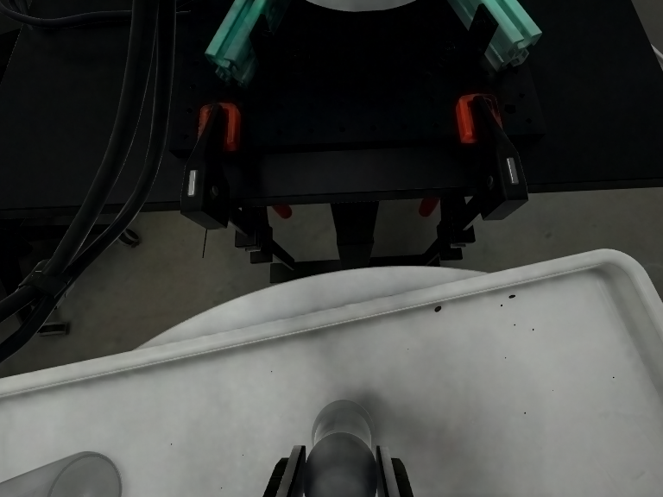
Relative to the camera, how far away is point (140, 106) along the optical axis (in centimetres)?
8.2

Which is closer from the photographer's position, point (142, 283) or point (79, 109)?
point (79, 109)

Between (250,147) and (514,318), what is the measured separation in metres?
0.271

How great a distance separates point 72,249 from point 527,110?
29.6 centimetres

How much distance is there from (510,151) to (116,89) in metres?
0.333

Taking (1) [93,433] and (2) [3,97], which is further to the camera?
(2) [3,97]

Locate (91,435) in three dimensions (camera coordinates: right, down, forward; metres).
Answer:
(-0.194, 0.154, 0.229)

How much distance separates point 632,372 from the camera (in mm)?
195

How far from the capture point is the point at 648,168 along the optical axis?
0.184m

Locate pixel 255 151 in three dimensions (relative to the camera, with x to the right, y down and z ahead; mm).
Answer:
(-60, -80, 217)

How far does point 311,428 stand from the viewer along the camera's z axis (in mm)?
211

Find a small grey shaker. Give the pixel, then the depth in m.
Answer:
(353, 458), 0.126 m

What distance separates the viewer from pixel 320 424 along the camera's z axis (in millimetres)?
171

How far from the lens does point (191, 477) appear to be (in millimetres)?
212

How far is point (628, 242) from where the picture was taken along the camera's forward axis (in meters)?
0.896

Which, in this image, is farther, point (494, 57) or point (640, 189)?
point (640, 189)

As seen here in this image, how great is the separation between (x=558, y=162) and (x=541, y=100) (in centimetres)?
6.2

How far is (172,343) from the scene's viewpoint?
8.55 inches
